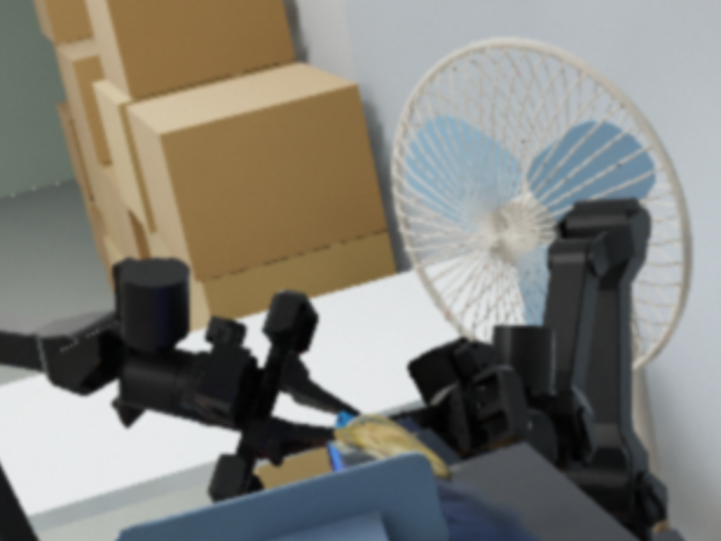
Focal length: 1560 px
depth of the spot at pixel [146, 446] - 7.4 ft
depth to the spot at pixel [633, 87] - 6.8 ft
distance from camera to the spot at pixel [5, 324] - 4.6 ft
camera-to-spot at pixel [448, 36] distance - 9.1 ft
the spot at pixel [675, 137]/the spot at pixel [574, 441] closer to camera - The spot at pixel [574, 441]
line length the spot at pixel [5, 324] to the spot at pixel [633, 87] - 3.3 ft
